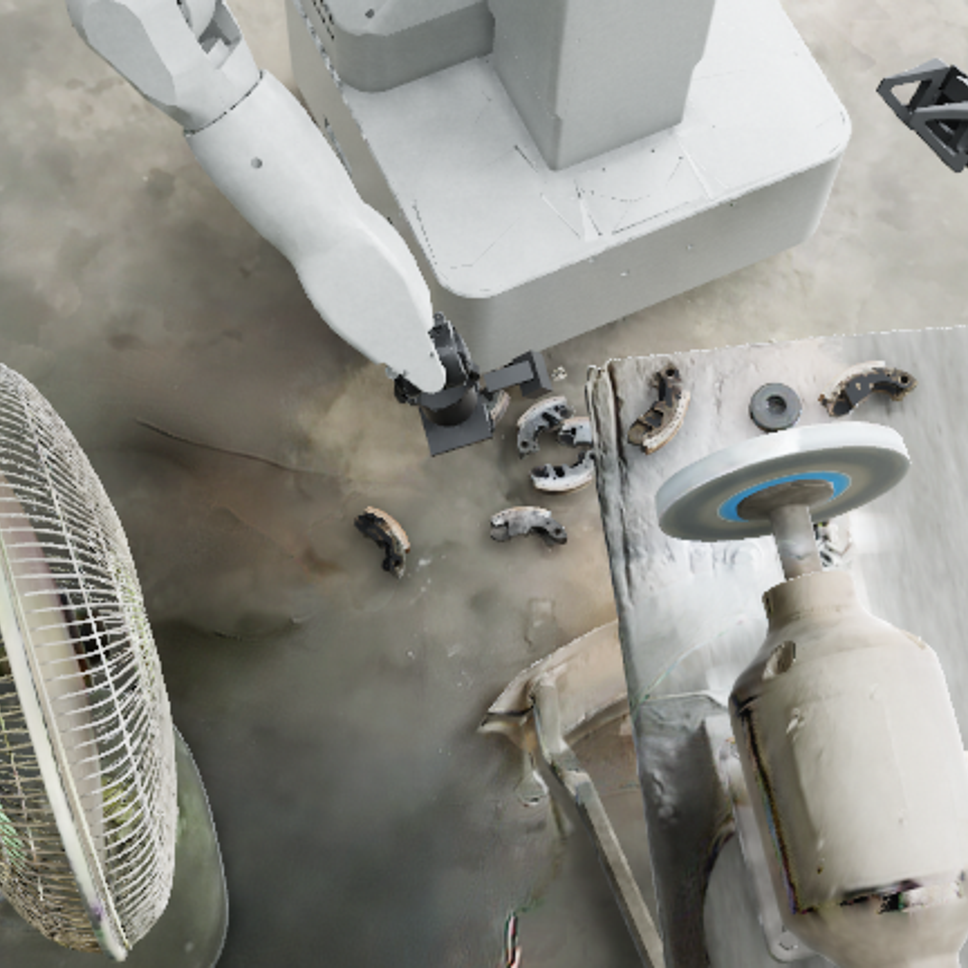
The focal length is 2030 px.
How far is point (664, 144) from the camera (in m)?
2.206
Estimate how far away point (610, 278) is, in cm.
222.5
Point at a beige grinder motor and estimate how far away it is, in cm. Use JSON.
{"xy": [890, 787], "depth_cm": 146.4}
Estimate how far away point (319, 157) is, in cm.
182.5
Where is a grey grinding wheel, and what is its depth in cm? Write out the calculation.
Position in the image: (801, 496)
Opposite edges: (665, 534), (907, 474)
Apparent size = sqrt((907 - 665)^2 + (534 - 474)^2) = 249 px
Physical size: about 20.1 cm
Distance from the camera = focal length * physical size / apparent size = 2030 * 20.1 / 249 = 163.9 cm
